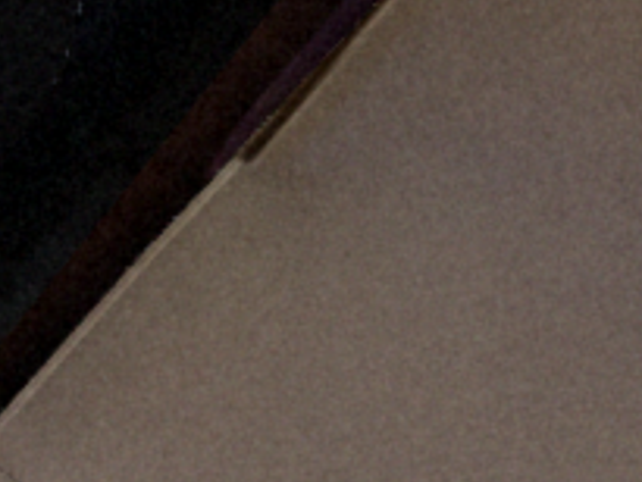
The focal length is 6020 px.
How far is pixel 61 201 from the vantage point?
2.456m

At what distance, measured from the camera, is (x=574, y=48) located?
2.187 m

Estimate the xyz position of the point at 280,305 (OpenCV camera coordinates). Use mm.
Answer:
(-15, 23, 2164)

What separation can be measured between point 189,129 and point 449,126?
114 millimetres

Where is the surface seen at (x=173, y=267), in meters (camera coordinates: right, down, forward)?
(-0.053, 0.010, 2.172)

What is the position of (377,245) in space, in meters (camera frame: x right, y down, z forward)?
(0.020, 0.002, 2.168)

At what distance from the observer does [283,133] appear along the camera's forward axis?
2.186 metres

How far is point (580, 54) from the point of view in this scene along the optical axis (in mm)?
2186

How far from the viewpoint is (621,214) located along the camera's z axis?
2.171 meters

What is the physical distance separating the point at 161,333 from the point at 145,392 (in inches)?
0.90

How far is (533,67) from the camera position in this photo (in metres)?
2.185

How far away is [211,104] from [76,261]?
7.8 cm

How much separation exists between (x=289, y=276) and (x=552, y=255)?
95 mm

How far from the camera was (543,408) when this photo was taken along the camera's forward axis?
2152mm

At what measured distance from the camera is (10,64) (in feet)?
7.211

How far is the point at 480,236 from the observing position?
2169 millimetres

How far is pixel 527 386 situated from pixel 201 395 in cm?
11.7

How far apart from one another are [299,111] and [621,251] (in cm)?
12.9
